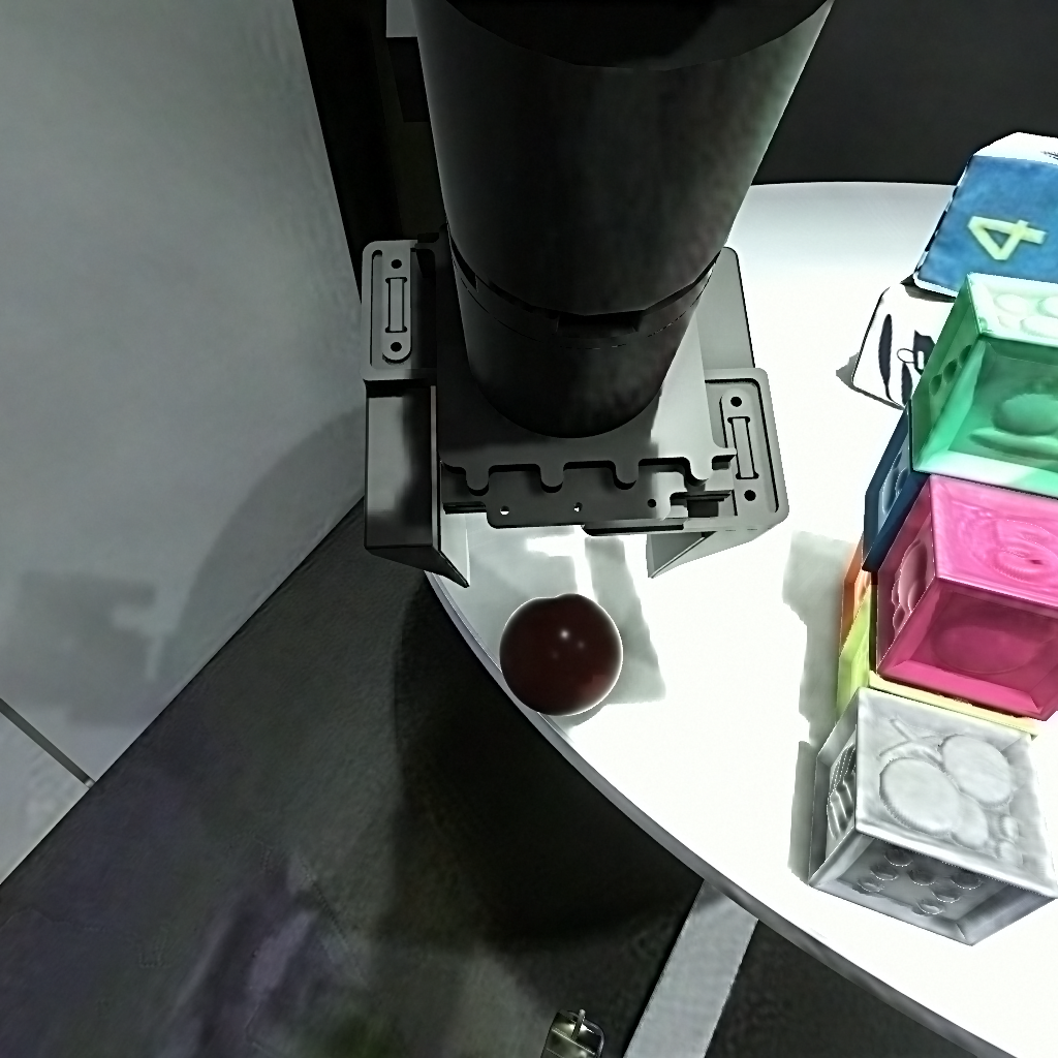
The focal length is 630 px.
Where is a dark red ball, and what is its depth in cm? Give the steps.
Pixel: (574, 657)
Edge pixels: (500, 665), (621, 645)
Apparent size = sqrt((621 - 500)**2 + (665 - 645)**2) = 123 px
Actual size ~ 5.3 cm
Depth = focal length * actual size / apparent size = 630 * 5.3 / 123 = 27.1 cm
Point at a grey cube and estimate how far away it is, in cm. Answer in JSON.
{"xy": [889, 826], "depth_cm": 19.4}
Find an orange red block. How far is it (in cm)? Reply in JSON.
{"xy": [853, 576], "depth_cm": 32.2}
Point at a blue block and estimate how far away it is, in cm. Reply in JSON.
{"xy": [898, 483], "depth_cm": 25.6}
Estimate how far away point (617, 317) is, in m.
0.123
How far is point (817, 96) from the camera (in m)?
0.955
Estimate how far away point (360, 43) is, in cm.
115.7
